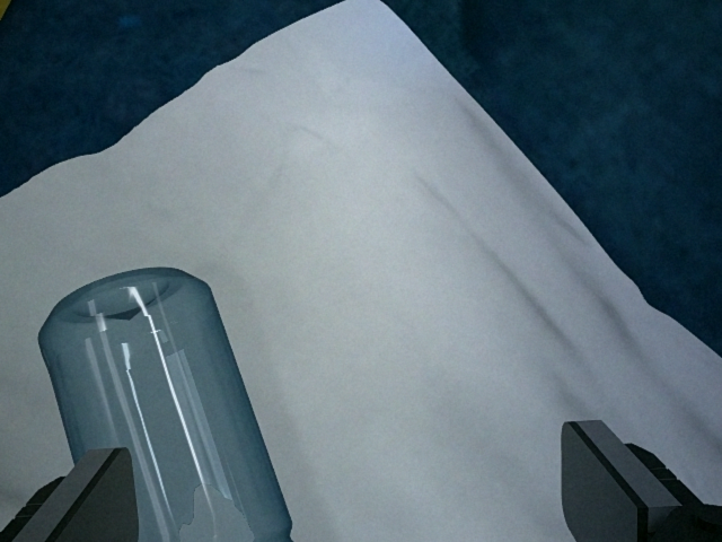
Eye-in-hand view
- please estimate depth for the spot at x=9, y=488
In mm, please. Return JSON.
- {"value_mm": 283}
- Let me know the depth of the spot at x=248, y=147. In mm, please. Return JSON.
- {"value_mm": 331}
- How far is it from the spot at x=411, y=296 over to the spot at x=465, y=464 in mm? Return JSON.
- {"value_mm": 72}
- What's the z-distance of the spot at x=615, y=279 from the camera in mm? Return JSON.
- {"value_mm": 307}
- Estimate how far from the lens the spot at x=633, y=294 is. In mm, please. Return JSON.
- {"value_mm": 306}
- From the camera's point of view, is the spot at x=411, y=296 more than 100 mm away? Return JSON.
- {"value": true}
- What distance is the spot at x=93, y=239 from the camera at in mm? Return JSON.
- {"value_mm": 314}
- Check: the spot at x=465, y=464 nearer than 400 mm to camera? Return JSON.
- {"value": true}
